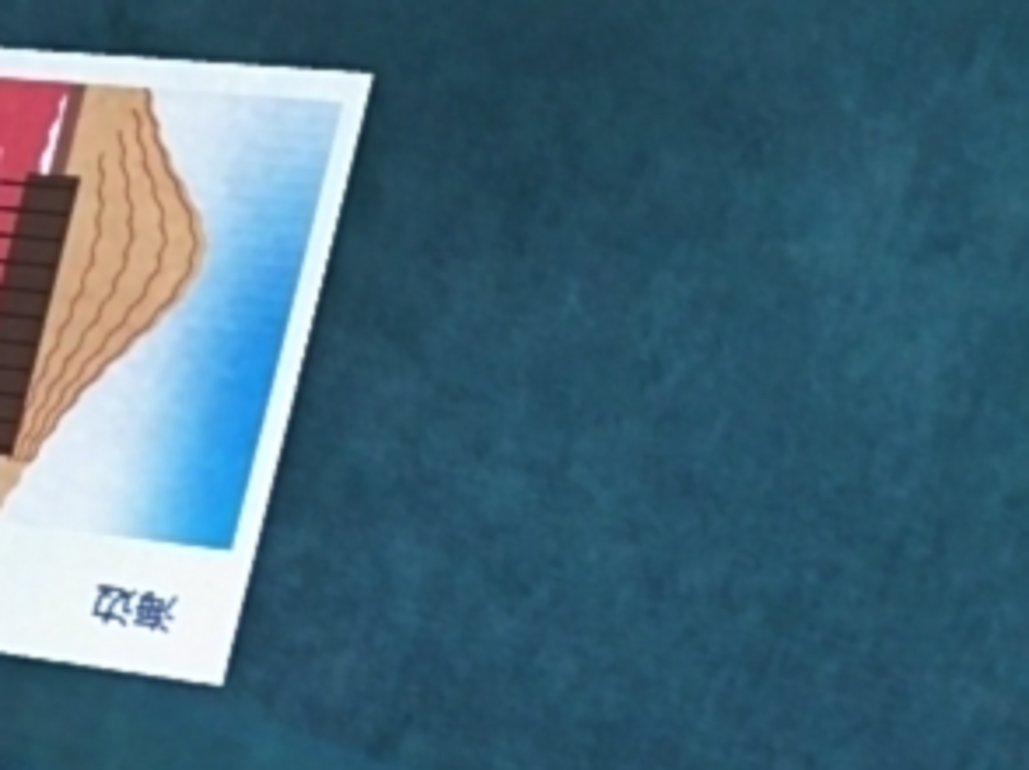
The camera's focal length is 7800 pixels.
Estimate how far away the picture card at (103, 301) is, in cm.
181.3
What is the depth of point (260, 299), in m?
1.713
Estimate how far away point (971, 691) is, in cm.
165.2
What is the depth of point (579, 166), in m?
1.709
